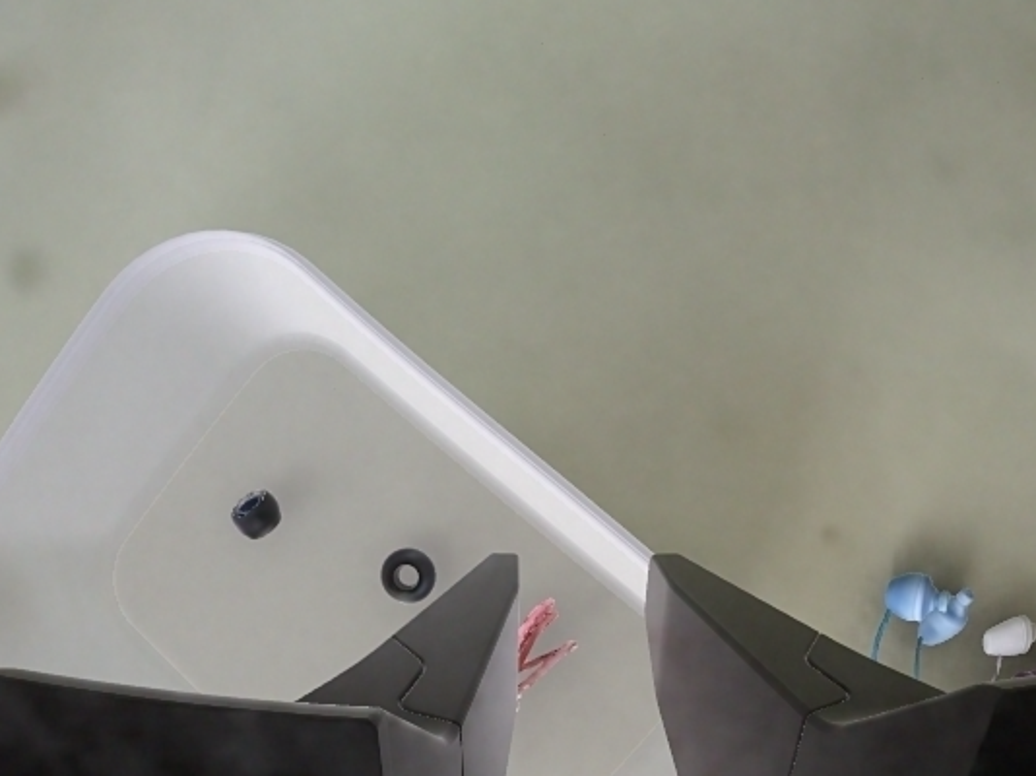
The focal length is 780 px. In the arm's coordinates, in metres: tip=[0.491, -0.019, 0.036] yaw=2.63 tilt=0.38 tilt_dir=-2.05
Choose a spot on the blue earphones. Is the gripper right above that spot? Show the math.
Blue earphones: at (947, 610)
Spot straight below the gripper: (556, 546)
Error right in the image ≈ 0.106 m
Error up in the image ≈ -0.017 m
Image right, in the arm's axes = (cos(yaw), sin(yaw)) = (cos(2.63), sin(2.63)) = (-0.872, 0.490)
Image up, in the arm's axes = (-sin(yaw), cos(yaw)) = (-0.490, -0.872)
Move = error right × image right + error up × image up = 0.106 × (-0.872, 0.490) + (-0.017) × (-0.490, -0.872) = (-0.084, 0.067) m
Target = tip + move = (0.491, -0.019) + (-0.084, 0.067) = (0.407, 0.048) m
Length of the move = √((-0.084)² + 0.067²) = 0.107 m
Lined up (within 0.02 m)? 0.107 ≥ 0.02, so no
